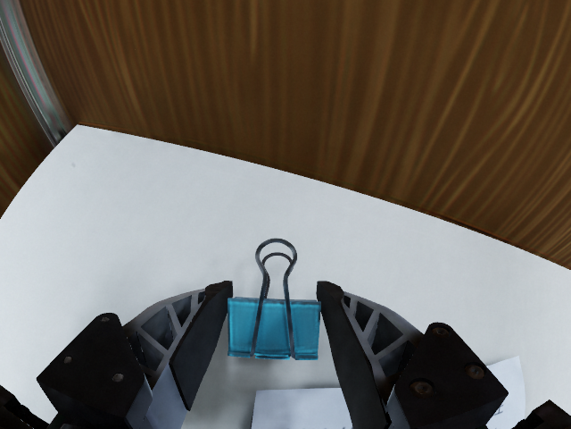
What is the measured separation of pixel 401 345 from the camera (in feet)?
0.20

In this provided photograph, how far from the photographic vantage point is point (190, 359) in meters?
0.07

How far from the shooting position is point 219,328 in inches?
3.84

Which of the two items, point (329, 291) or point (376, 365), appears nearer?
point (376, 365)

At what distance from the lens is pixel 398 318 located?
7.5 cm

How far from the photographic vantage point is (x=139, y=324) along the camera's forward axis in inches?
2.59

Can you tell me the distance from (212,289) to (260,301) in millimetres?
21

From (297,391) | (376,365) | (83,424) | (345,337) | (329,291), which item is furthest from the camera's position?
(297,391)

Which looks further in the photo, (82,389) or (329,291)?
(329,291)

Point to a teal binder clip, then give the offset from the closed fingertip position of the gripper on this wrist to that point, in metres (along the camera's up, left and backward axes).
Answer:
(281, 340), offset (-0.018, -0.003, 0.011)

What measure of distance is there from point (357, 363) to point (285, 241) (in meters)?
0.06

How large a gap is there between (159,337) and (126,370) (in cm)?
3.7

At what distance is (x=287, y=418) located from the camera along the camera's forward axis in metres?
0.11

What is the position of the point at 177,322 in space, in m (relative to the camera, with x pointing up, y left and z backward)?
(-0.033, 0.033, -0.070)

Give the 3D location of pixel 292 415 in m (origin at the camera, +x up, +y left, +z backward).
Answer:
(-0.111, -0.004, -0.115)

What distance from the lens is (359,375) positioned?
0.06 m

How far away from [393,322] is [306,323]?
46mm

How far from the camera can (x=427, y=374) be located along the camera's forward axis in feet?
0.14
